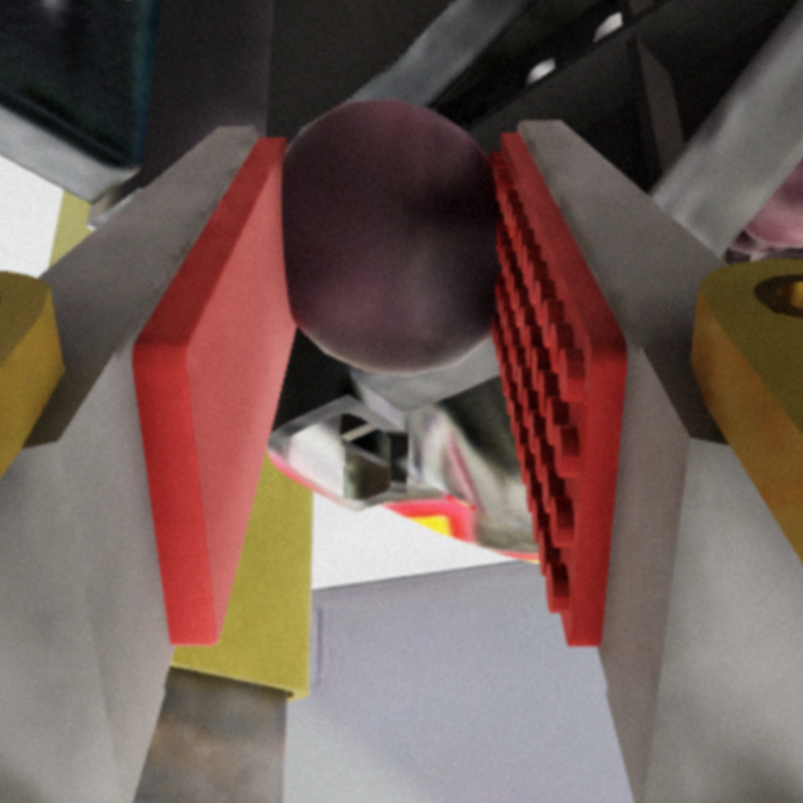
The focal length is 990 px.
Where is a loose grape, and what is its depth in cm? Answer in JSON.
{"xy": [404, 273], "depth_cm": 9.6}
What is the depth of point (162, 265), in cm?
6.5
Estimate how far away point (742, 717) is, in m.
0.05
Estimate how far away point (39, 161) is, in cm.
18.8
